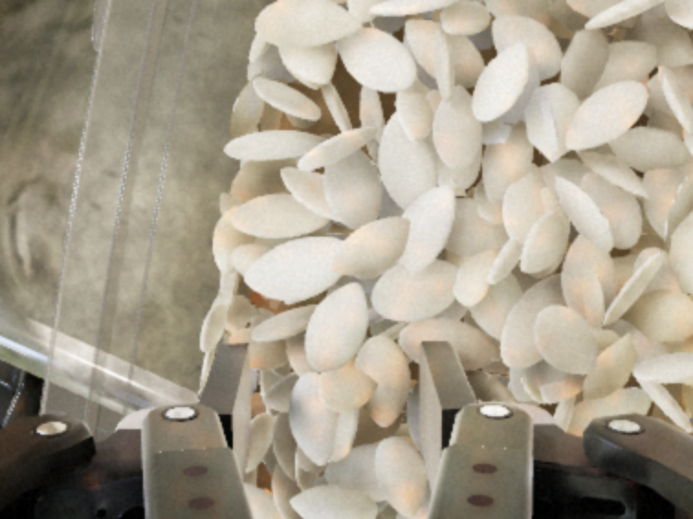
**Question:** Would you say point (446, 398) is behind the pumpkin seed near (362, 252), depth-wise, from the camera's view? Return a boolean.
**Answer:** false

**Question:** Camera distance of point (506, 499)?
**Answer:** about 0.121m

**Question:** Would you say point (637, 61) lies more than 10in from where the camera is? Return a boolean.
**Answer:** false

